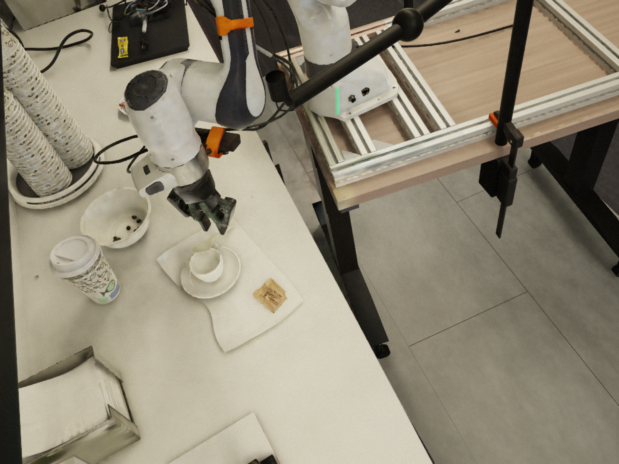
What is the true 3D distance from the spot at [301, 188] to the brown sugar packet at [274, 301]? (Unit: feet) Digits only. 4.5
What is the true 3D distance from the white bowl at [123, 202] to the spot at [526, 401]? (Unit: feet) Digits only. 4.3
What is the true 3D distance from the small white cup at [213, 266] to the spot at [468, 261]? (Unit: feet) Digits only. 3.9
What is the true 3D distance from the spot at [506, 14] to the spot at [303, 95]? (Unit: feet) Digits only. 3.5
